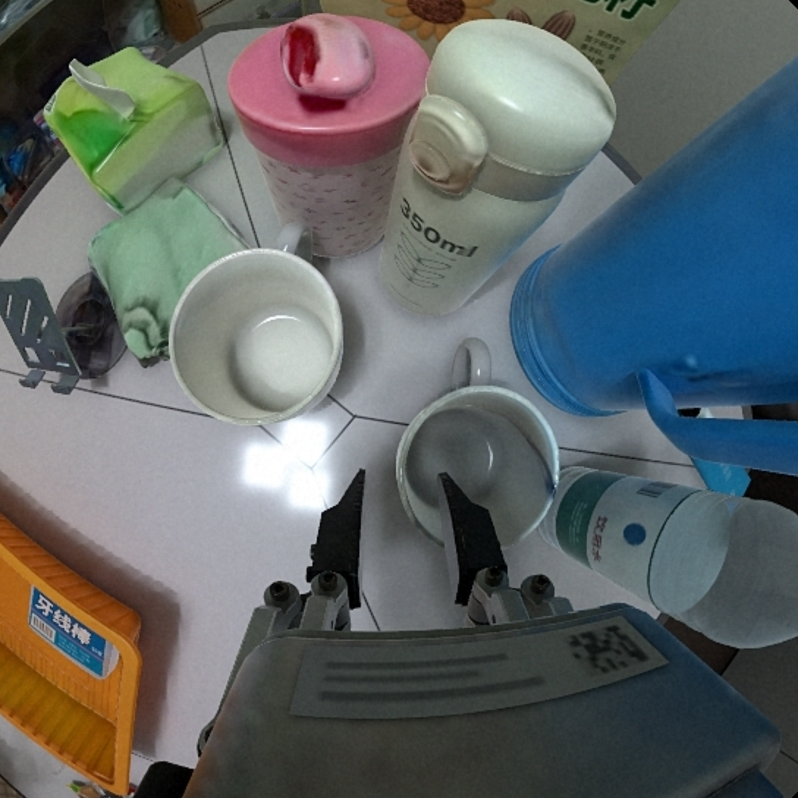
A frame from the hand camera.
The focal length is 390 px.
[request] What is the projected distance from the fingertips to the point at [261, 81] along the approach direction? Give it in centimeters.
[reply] I'd say 2.3cm.
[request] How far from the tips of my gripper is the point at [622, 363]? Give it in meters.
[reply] It measures 0.114m.
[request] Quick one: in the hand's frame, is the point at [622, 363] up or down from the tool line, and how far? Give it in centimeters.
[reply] The up/down move of the end effector in its own frame that lines it up with the point at [622, 363] is 4.6cm up.
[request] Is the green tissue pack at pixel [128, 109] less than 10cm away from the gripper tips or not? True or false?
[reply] false
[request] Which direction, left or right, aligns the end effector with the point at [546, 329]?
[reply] Right, judging by the image.
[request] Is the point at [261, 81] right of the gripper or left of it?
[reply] That's left.
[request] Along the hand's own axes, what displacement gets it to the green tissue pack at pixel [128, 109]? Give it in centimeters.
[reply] Shift 15.5cm to the left, 18.7cm up and 7.3cm forward.
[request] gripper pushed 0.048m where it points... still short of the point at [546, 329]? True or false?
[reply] true
